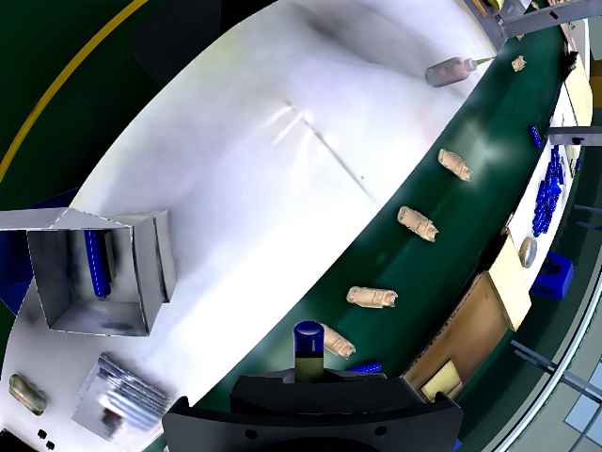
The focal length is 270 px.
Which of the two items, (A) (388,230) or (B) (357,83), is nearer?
(B) (357,83)

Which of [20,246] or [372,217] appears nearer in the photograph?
[372,217]

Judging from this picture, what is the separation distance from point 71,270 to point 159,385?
0.228 m

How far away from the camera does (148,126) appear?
258mm

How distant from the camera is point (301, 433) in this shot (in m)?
0.063

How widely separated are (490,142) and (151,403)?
75.4 centimetres

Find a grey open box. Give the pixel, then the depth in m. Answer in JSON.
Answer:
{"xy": [128, 305], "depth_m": 0.215}

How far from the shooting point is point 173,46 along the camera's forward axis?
0.644 m

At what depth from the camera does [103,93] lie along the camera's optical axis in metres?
0.780

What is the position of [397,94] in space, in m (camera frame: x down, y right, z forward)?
(-0.193, 0.142, 0.341)

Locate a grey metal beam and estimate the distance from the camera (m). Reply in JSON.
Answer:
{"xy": [524, 24], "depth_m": 0.331}

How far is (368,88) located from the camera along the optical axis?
12.86 inches

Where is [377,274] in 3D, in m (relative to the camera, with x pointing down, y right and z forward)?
(0.076, 0.120, 0.399)

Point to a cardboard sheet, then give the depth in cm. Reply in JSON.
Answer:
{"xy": [472, 320], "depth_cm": 48.8}

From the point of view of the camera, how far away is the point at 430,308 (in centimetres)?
45.4

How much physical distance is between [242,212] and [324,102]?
17.3cm

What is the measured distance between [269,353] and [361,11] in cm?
53.7

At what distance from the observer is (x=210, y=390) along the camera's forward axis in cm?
35.3

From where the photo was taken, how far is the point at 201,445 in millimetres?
62
